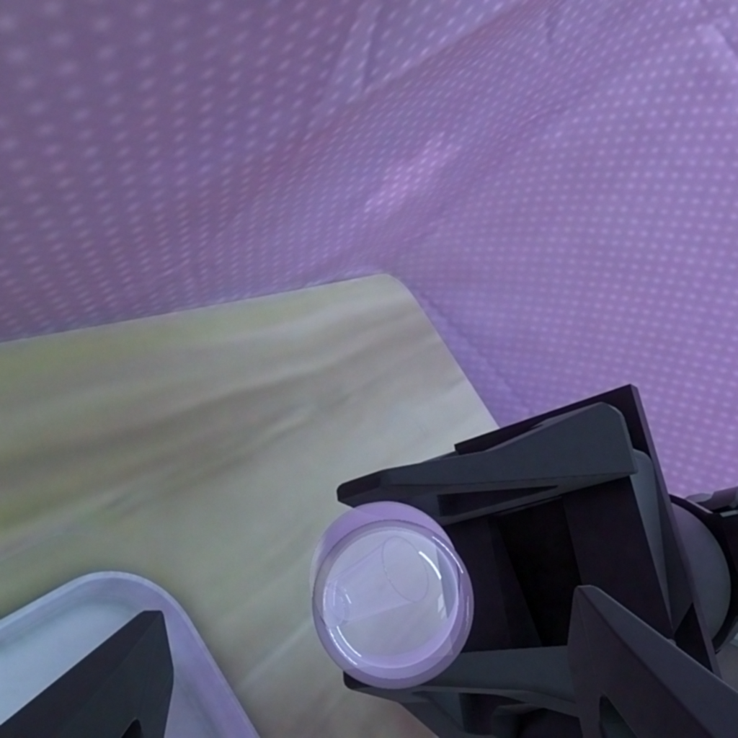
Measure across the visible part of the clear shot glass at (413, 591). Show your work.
Physical size ≈ 2.3 cm
Edge pixels: (312, 604), (471, 585)
Size in the image = √((471 − 312)² + (604 − 585)²) = 160 px
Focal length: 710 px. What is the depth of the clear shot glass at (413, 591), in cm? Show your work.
Depth = focal length × physical size ÷ size in the image = 710 × 2.3 ÷ 160 = 10.2 cm
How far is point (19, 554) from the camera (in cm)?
26.8
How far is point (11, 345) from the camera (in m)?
0.314
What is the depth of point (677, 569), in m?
0.193
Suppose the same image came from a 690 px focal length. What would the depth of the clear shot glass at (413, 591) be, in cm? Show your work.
Depth = focal length × physical size ÷ size in the image = 690 × 2.3 ÷ 160 = 9.9 cm
